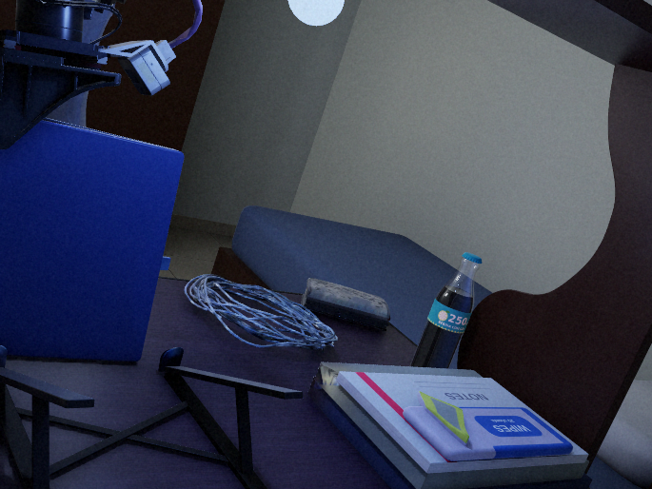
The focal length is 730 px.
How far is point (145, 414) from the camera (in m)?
0.714
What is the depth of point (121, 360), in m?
0.784
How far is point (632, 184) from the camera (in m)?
0.886
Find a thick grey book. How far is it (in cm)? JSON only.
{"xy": [374, 430], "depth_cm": 76.7}
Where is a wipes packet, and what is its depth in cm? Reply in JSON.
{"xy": [489, 441], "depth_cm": 75.0}
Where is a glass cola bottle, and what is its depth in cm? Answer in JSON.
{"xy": [449, 330], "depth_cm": 101.4}
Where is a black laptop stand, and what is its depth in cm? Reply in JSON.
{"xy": [34, 483], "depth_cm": 54.8}
